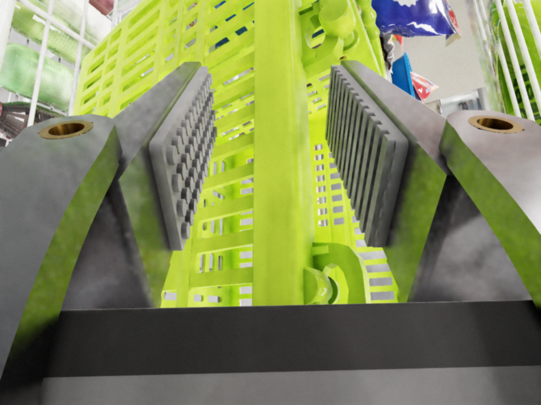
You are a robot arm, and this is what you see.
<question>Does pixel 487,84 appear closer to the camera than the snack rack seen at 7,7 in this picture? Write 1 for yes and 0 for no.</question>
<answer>0</answer>
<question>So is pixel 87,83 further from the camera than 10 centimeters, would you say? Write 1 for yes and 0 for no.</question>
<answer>1</answer>
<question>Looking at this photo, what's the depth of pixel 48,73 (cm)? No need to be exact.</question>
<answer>44 centimeters</answer>
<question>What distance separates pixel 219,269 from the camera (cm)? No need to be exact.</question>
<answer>35 centimeters</answer>
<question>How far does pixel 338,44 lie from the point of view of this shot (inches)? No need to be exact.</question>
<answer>4 inches</answer>
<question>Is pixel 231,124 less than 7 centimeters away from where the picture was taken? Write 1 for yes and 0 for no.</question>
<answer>0</answer>
